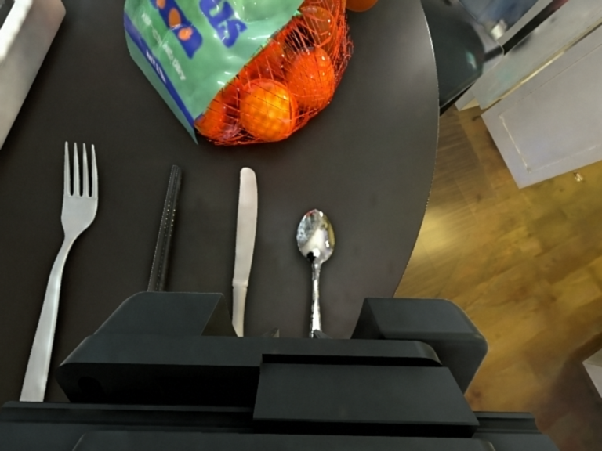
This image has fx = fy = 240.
[request] What is the distance between the camera and the chopstick located at <171, 220>, in cm? Reply in plain English.
[reply] Roughly 20.2 cm.
[request] Less than 30 cm between the lens and the fork located at <72, 223>?
[reply] yep
[request] Give me the depth of point <76, 206>. I need it in cm. Reply in plain English.
[reply] About 19.3 cm.
